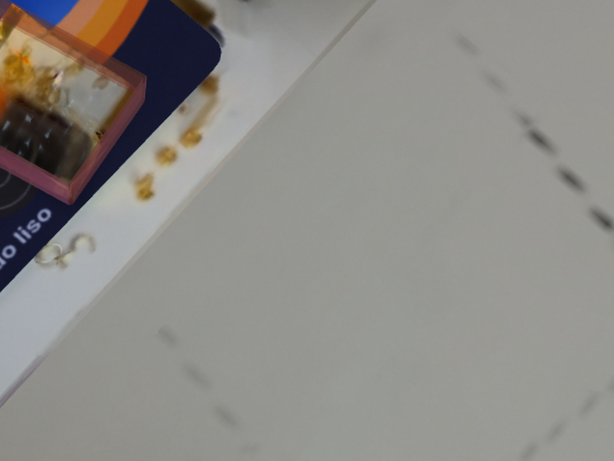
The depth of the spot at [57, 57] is 104 cm.
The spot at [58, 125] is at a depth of 104 cm.
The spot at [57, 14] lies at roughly 106 cm from the camera.
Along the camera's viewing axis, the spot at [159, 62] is 106 cm out.
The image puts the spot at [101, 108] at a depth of 104 cm.
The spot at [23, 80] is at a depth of 104 cm.
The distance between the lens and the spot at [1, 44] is 104 cm.
